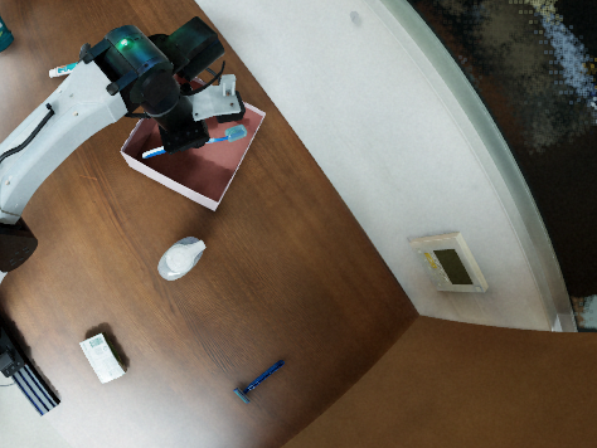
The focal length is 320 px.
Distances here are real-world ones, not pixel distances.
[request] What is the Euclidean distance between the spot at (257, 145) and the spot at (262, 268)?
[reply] Roughly 250 mm in a straight line.
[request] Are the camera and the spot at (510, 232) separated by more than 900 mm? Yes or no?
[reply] no
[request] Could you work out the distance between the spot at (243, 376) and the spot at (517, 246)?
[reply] Around 529 mm.
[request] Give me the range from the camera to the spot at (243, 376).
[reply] Somewhere near 574 mm.
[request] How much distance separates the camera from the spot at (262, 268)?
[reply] The depth is 612 mm.
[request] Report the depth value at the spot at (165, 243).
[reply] Depth: 555 mm.
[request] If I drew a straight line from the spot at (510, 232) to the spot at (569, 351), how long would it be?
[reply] approx 222 mm
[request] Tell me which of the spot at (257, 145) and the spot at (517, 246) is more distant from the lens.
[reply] The spot at (257, 145) is more distant.
